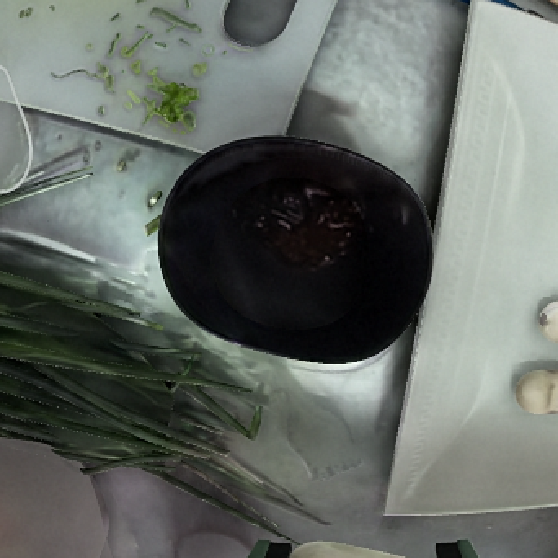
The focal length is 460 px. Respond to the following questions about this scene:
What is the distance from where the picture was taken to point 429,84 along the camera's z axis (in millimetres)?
225

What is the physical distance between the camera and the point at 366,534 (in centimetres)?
28.8

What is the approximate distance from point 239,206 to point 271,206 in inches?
0.65

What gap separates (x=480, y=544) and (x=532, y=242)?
0.777 feet

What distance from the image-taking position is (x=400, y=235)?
7.95 inches

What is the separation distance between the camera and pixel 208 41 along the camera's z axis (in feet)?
0.713

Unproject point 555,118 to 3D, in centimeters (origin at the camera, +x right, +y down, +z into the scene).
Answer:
(14.9, -9.2, 21.2)

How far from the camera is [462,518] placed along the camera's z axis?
0.284 m

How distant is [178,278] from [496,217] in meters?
0.167

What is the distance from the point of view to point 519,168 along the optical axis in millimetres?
222

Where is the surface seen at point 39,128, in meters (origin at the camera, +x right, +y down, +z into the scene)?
(-0.142, -0.087, 0.237)

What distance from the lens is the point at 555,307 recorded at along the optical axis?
0.739 ft

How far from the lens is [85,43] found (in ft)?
0.718

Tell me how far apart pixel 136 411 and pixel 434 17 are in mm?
271

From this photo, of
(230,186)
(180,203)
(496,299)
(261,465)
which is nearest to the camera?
(180,203)

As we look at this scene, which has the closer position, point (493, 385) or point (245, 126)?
point (245, 126)

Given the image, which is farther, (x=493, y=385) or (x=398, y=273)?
(x=493, y=385)
